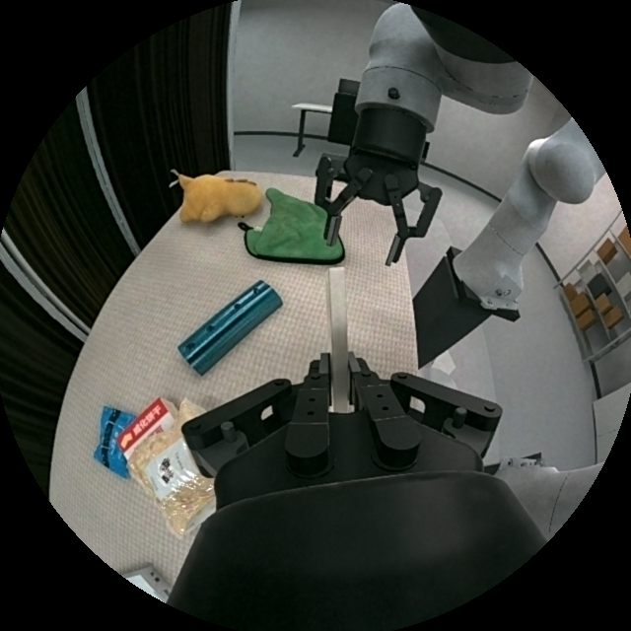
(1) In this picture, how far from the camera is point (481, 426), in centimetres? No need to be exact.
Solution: It's roughly 6 centimetres from the lens.
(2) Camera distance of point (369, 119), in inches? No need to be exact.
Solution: Approximately 6 inches.
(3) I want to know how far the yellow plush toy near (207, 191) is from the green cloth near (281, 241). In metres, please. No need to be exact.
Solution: Best guess: 0.21 metres.
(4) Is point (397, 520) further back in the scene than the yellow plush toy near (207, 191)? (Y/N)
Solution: N.
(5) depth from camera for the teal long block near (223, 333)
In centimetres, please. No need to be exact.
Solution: About 29 centimetres from the camera.
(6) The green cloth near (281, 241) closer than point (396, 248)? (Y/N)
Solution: N.
